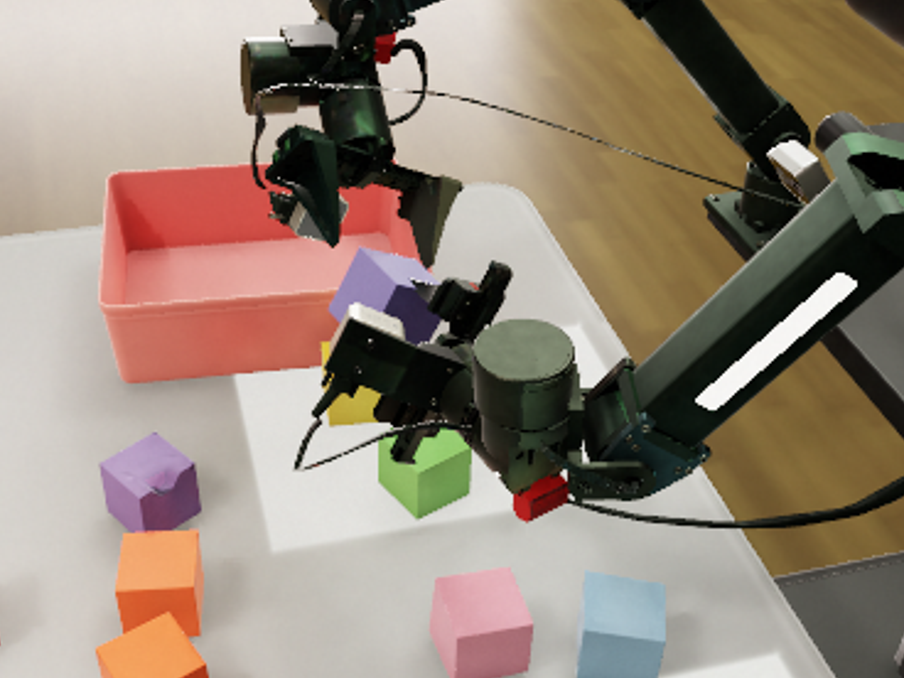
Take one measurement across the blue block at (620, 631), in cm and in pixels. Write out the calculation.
Physical span ≈ 6.5 cm
Edges: (577, 624), (665, 639)
Apparent span = √((665 - 577)² + (639 - 624)²) = 89 px
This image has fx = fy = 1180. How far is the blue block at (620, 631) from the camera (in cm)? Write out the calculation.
Distance from the camera = focal length · physical span / apparent span = 1180 · 6.5 / 89 = 86.2 cm
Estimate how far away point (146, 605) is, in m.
0.907
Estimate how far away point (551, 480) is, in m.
0.801
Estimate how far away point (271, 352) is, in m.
1.179
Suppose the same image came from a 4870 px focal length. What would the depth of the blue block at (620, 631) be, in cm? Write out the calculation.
Distance from the camera = focal length · physical span / apparent span = 4870 · 6.5 / 89 = 355.7 cm
